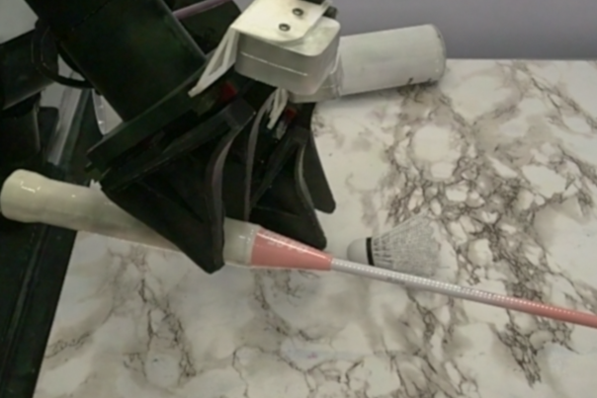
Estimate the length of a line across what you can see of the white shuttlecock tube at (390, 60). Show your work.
Physical size ≈ 6.5 cm
Opposite edges: (386, 30), (395, 86)
Size in the image = √((395 − 386)² + (86 − 30)²) = 57 px
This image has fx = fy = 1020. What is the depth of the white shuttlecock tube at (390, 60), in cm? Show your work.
Depth = focal length × physical size / size in the image = 1020 × 6.5 / 57 = 116.3 cm
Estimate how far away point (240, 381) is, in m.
0.775
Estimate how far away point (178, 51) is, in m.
0.529
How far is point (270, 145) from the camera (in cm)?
84.0
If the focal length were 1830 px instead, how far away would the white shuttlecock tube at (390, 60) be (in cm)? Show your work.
Depth = focal length × physical size / size in the image = 1830 × 6.5 / 57 = 208.7 cm
